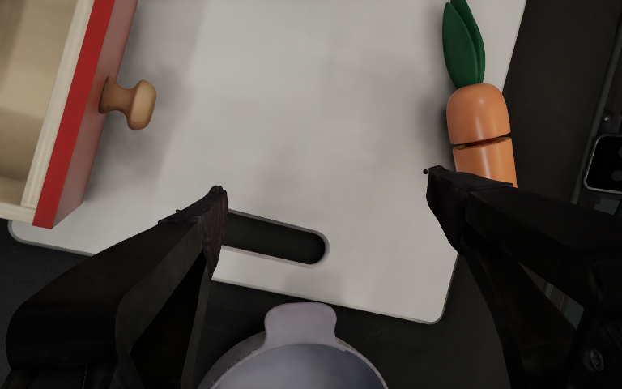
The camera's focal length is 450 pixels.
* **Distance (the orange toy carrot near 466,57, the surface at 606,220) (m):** 0.22
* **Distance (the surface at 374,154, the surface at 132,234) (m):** 0.16
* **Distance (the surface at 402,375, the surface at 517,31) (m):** 0.26
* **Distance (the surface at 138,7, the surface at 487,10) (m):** 0.23
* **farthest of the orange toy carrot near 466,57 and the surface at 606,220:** orange toy carrot near 466,57
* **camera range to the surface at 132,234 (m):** 0.25
